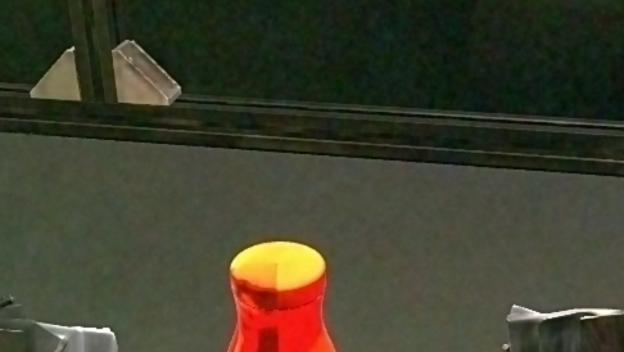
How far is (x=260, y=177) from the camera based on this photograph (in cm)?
40.8

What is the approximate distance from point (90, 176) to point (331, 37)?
0.439 ft

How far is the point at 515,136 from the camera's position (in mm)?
412

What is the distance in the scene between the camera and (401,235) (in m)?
0.357

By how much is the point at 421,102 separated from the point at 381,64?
2.8 cm

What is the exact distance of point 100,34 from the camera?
432 mm

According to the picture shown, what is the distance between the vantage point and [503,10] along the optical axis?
409 millimetres

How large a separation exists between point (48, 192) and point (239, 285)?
0.782 feet

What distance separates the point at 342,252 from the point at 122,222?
0.096 m

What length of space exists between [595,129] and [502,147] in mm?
43

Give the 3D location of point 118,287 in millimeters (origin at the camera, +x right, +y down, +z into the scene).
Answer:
(-72, 41, 324)

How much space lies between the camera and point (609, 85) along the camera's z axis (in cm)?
41.4

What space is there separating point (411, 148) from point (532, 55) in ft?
0.235

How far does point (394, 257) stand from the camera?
0.341 meters

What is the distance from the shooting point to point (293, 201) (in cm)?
38.6

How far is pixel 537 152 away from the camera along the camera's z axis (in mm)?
419

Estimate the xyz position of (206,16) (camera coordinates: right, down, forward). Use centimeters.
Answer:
(-5.3, -7.9, 43.9)

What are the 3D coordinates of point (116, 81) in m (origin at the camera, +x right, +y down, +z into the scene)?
(-0.098, -0.047, 0.442)
